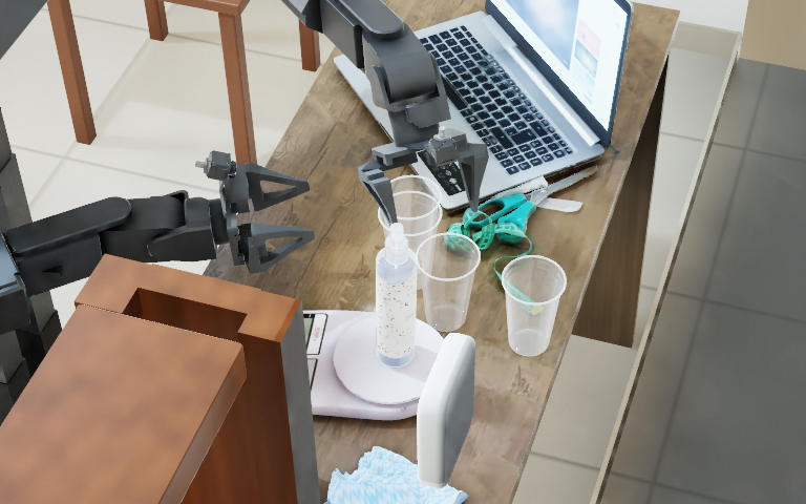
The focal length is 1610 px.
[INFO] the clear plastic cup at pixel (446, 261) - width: 0.06 metres
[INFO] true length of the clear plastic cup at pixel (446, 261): 0.13 metres
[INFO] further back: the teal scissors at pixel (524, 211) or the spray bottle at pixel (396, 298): The teal scissors
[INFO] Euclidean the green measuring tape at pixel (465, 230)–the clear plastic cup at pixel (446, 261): 0.12 metres
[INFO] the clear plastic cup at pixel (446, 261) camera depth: 2.00 metres
